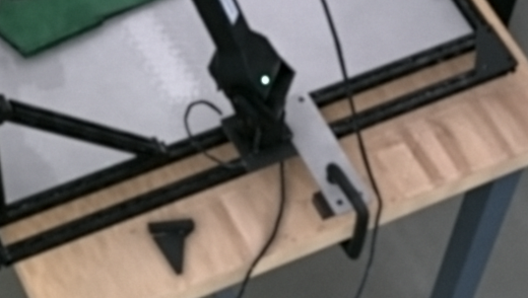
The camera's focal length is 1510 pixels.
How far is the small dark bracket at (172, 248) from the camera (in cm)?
198.5
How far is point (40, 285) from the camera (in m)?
1.851
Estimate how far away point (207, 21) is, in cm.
178.7
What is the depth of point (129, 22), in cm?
207.3
